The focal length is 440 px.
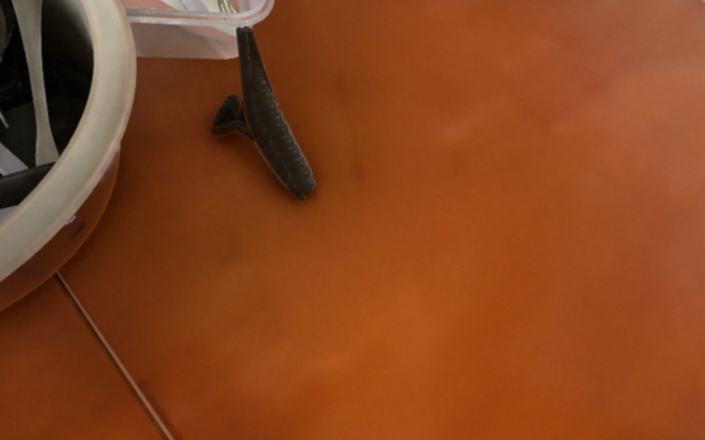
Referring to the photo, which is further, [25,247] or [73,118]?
[73,118]

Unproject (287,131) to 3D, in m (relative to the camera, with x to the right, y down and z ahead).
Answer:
(-0.044, -0.058, 0.290)

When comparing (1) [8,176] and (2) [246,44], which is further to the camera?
(2) [246,44]

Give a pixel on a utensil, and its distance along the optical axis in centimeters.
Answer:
(32, 1), 25.3 centimeters

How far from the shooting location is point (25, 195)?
206 mm

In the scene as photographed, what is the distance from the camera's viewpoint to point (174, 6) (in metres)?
0.319

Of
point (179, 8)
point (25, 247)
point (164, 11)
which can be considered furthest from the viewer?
point (179, 8)

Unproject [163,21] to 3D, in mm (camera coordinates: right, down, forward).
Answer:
(-119, -124, 274)

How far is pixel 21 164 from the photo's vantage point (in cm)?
22.1

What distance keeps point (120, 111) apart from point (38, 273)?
0.324ft

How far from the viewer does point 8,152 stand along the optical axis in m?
0.220

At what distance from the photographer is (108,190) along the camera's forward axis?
0.258 m

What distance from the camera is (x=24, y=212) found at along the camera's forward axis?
0.177m

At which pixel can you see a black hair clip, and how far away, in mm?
(263, 119), 279 mm

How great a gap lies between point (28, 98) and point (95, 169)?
0.127 m

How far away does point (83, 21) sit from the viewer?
23.4 centimetres

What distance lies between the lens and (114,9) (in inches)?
8.82
